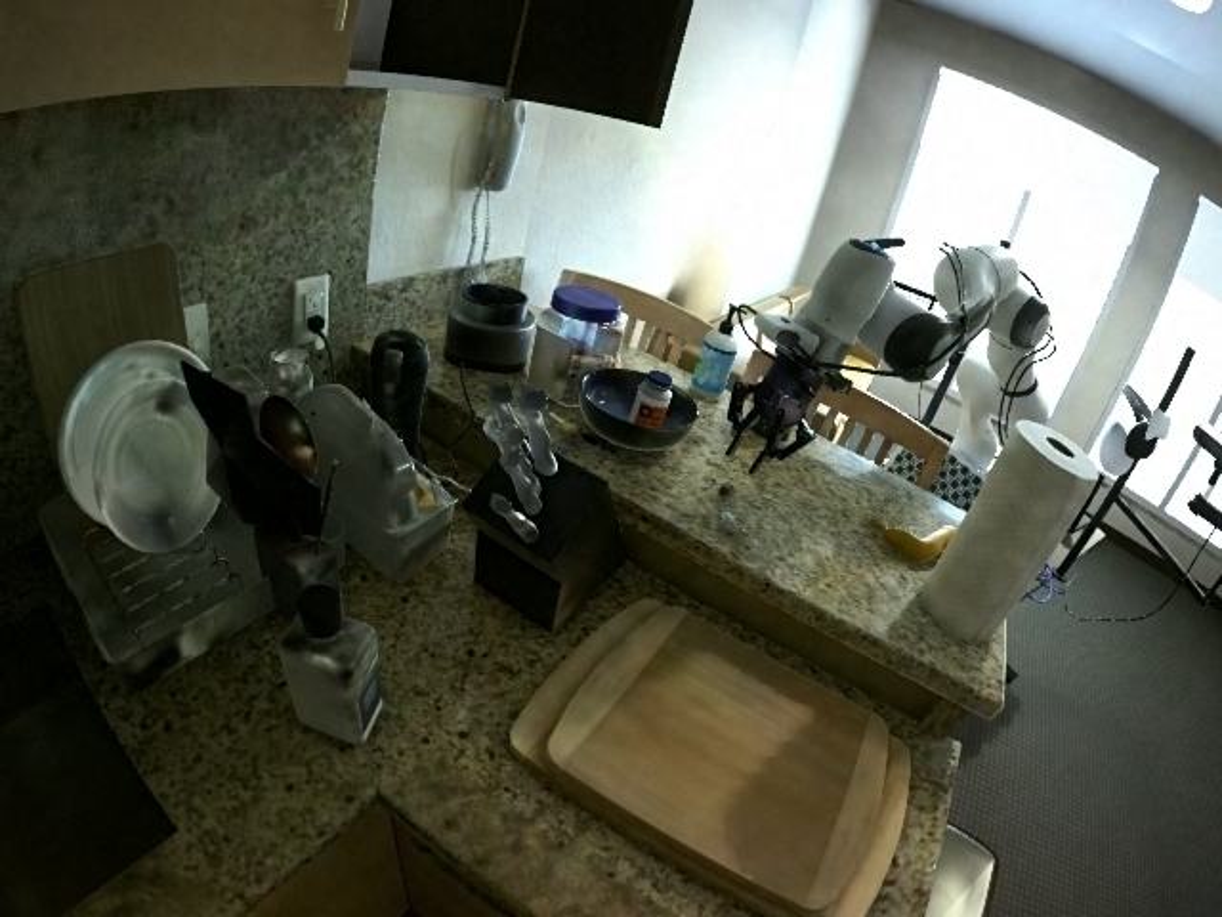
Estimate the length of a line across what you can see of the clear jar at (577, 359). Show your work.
Actual size ≈ 14.4 cm
Edges: (530, 350), (614, 367)
Size in the image = sqrt((614 - 530)^2 + (367 - 350)^2) = 86 px
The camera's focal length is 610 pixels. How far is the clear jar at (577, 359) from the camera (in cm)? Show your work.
Depth = focal length * actual size / size in the image = 610 * 14.4 / 86 = 102.1 cm
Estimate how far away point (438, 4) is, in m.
0.68
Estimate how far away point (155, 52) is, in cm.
30.4
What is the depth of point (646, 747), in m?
0.59
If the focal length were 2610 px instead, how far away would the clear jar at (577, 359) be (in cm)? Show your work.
Depth = focal length * actual size / size in the image = 2610 * 14.4 / 86 = 437.0 cm
